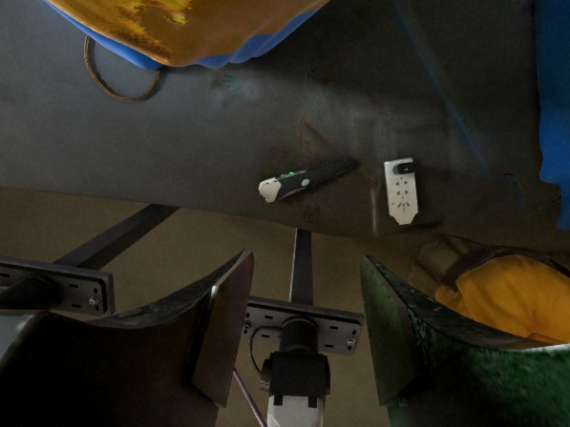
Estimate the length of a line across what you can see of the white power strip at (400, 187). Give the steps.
Actual span ~ 12.2 cm
Edges: (398, 159), (404, 223)
Span in the image = sqrt((404 - 398)**2 + (223 - 159)**2) = 64 px
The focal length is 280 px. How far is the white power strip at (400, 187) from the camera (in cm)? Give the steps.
Depth = focal length * actual span / span in the image = 280 * 12.2 / 64 = 53.4 cm
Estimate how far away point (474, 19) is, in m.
0.428
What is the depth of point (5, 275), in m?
0.452
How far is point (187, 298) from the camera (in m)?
0.087
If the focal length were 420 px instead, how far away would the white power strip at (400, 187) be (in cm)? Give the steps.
Depth = focal length * actual span / span in the image = 420 * 12.2 / 64 = 80.1 cm
